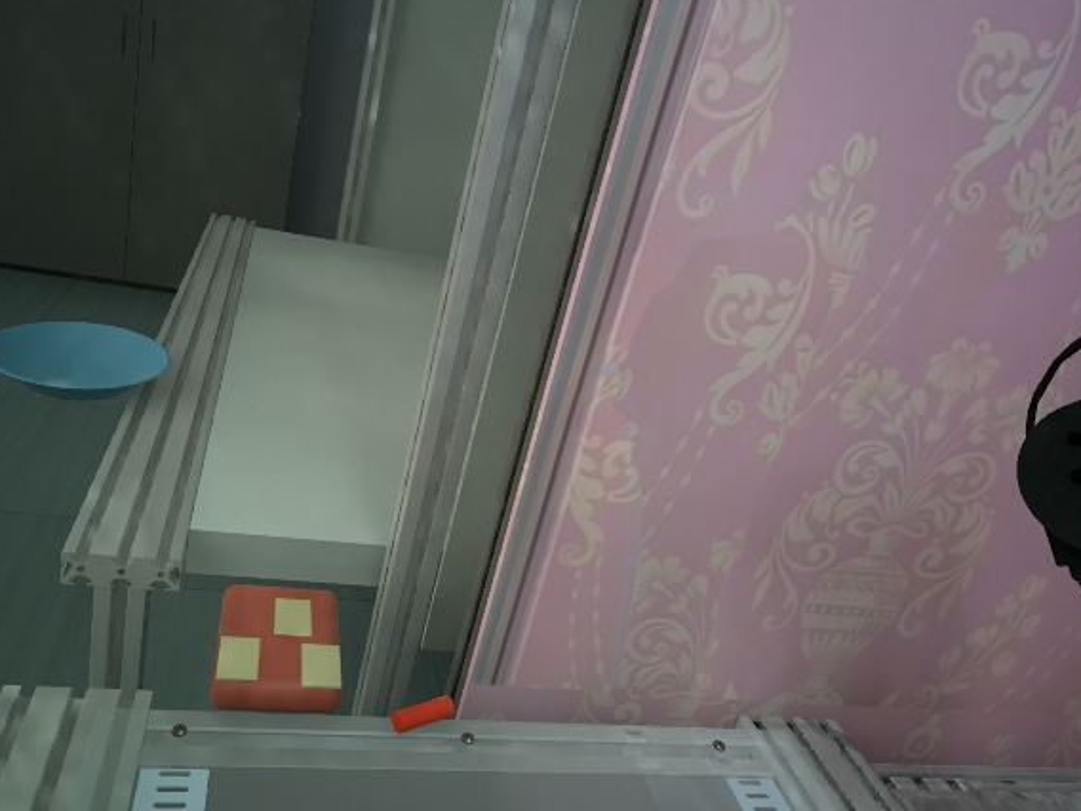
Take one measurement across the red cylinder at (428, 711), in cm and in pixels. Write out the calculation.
Physical size ≈ 4.3 cm
Edges: (392, 724), (452, 704)
Size in pixels = sqrt((452 - 392)^2 + (724 - 704)^2) = 63 px
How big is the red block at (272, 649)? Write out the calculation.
Physical size ≈ 8.2 cm
Edges: (217, 646), (340, 653)
Size in pixels = sqrt((340 - 217)^2 + (653 - 646)^2) = 123 px
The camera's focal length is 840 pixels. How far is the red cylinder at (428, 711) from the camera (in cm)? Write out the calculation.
Depth = focal length * physical size / size in pixels = 840 * 4.3 / 63 = 57.3 cm
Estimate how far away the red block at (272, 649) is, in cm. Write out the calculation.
Depth = focal length * physical size / size in pixels = 840 * 8.2 / 123 = 56.0 cm
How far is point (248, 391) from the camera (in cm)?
99.3
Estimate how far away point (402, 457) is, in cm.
92.2
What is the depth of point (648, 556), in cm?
57.4
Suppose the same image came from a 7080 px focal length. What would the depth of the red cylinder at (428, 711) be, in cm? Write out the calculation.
Depth = focal length * physical size / size in pixels = 7080 * 4.3 / 63 = 483.2 cm
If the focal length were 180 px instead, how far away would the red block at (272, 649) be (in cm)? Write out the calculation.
Depth = focal length * physical size / size in pixels = 180 * 8.2 / 123 = 12.0 cm
